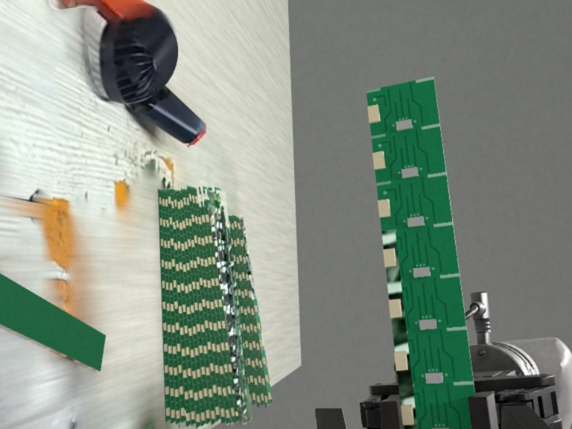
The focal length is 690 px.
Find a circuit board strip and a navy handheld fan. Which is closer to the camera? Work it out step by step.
Circuit board strip: at (415, 141), depth ≈ 30.2 cm
Navy handheld fan: at (132, 28), depth ≈ 58.8 cm
Compare the depths: 30.2 < 58.8
Answer: circuit board strip
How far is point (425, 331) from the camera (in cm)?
28.7
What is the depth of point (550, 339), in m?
0.56
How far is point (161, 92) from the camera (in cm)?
65.9
